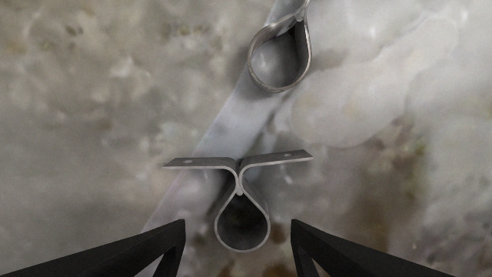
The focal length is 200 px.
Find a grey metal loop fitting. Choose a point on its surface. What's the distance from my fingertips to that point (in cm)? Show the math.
Where the fingertips would meet: pixel (238, 229), depth ≈ 11.1 cm
Grey metal loop fitting: pixel (273, 29), depth ≈ 11.6 cm
Forward = object depth − fingertip depth = 11.6 − 11.1 = 0.5 cm
Right of the fingertips ≈ 2.1 cm
Down from the fingertips ≈ -11.6 cm
Straight-line distance = √(forward² + right² + down²) = √(0.5² + 2.1² + (-11.6)²) = 11.8 cm
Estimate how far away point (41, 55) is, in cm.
13.8
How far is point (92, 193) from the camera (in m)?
0.153
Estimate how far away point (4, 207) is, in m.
0.156
